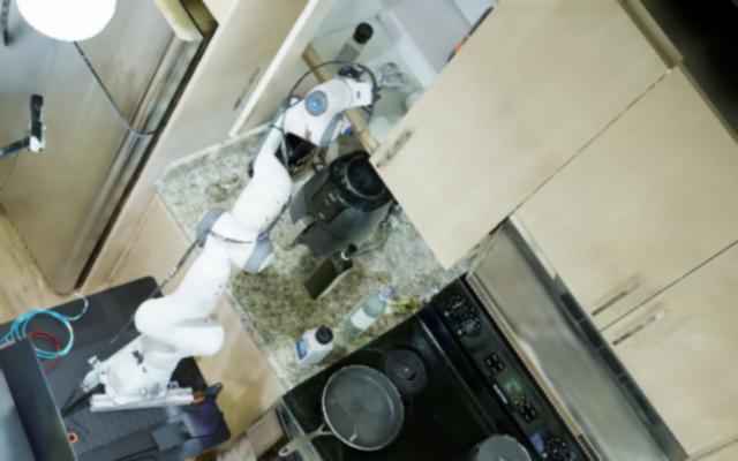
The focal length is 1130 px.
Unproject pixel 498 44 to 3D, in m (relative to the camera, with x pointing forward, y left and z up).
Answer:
(2.804, -0.321, 0.461)

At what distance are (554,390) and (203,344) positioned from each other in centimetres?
96.9

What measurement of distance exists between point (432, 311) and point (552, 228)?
936 mm

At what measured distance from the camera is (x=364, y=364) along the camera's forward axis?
12.025 feet

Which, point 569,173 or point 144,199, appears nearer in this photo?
point 569,173

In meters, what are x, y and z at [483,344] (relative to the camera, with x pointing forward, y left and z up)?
(3.624, -0.367, -0.363)

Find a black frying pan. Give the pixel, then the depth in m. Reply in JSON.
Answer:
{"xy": [367, 412], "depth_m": 3.574}

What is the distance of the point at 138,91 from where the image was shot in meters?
3.249

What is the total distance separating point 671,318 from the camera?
8.953 ft

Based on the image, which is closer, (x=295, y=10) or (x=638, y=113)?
(x=638, y=113)

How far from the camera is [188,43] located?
3005 millimetres

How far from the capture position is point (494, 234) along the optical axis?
10.020 feet

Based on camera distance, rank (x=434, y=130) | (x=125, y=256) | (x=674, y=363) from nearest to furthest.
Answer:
(x=674, y=363) → (x=434, y=130) → (x=125, y=256)

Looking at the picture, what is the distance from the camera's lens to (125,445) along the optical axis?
3378 millimetres

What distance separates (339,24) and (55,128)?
1.043 metres

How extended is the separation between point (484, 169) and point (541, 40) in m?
0.438

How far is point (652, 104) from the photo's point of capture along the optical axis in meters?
2.535

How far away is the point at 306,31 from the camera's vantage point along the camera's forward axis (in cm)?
298.9

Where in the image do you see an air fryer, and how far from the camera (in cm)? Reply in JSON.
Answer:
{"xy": [316, 237], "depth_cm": 374.7}

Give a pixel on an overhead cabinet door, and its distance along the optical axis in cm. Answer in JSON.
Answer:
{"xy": [539, 67], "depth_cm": 273.7}
